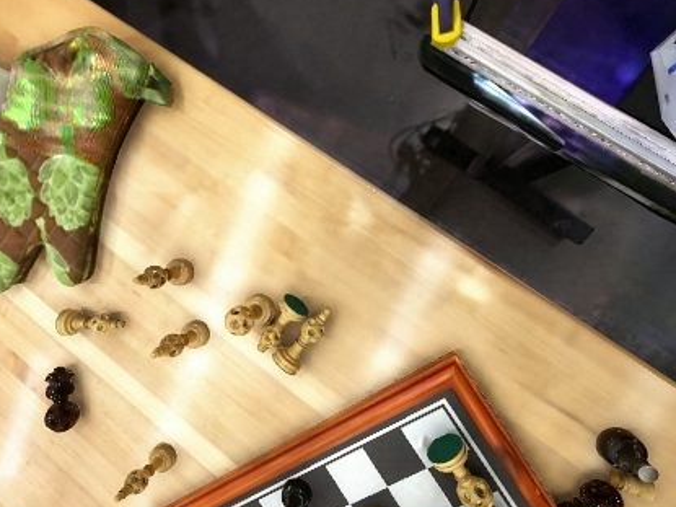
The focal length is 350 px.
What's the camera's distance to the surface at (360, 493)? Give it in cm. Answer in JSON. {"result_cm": 30.8}
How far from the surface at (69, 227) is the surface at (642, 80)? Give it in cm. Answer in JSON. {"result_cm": 59.0}
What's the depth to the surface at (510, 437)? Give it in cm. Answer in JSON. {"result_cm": 29.4}
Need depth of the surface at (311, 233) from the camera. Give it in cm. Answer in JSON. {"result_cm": 32.5}
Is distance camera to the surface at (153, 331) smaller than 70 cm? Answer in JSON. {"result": true}
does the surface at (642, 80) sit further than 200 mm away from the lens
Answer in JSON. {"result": true}
